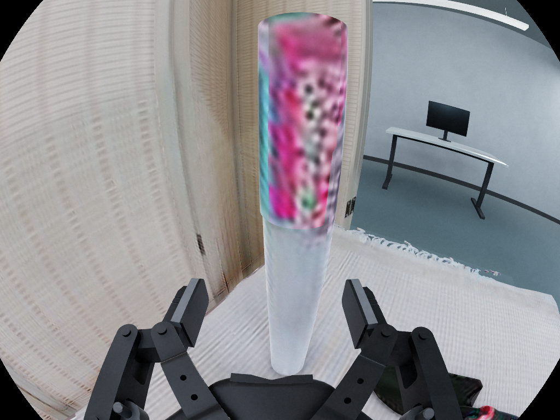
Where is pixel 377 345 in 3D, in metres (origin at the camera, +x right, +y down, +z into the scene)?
(0.041, 0.057, 0.073)

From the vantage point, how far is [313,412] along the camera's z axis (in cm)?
5.0

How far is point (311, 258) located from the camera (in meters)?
0.11

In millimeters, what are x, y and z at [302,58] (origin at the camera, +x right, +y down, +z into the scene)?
(8, -55, 66)

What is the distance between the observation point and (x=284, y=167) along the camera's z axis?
8.9 cm

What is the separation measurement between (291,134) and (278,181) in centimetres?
2.2

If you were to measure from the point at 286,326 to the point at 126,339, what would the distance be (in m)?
0.11

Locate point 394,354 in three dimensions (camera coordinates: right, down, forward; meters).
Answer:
(0.052, 0.066, 0.075)

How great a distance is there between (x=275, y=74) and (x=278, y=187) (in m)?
0.05

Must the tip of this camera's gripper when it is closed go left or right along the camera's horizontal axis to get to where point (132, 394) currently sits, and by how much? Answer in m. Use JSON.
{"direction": "left", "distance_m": 0.059}

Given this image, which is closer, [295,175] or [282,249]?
[295,175]

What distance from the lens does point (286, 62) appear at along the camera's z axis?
6.8cm

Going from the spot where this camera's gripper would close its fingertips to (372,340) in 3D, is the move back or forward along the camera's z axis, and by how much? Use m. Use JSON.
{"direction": "back", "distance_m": 0.054}

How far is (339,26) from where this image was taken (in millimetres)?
62

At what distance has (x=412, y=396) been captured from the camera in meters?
0.06

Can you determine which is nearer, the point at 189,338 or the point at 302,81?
the point at 302,81

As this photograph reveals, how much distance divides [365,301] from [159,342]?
0.330 feet

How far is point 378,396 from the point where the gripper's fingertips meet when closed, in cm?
20.3

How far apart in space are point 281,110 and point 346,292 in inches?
4.06

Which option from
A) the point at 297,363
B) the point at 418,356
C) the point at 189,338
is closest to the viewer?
the point at 418,356

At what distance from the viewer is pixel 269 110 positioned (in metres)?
0.08

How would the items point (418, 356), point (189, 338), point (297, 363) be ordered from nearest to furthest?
point (418, 356) < point (189, 338) < point (297, 363)

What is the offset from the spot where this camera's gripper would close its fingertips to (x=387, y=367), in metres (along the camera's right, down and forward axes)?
(0.138, 0.151, 0.071)

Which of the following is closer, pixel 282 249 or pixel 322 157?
pixel 322 157

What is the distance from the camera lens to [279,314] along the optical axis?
0.14 metres

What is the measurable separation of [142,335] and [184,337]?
21mm

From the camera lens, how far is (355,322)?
0.10m
